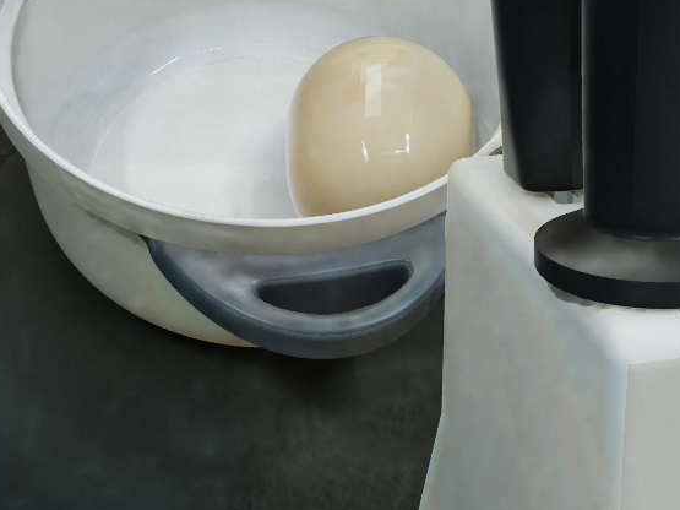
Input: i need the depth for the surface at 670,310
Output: around 11.0 cm
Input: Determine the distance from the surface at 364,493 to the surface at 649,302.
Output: around 14.4 cm
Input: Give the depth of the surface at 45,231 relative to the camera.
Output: around 28.1 cm
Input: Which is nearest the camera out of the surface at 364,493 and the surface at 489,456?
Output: the surface at 489,456
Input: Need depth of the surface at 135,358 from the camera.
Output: around 26.1 cm
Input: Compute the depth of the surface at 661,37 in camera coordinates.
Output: around 10.5 cm
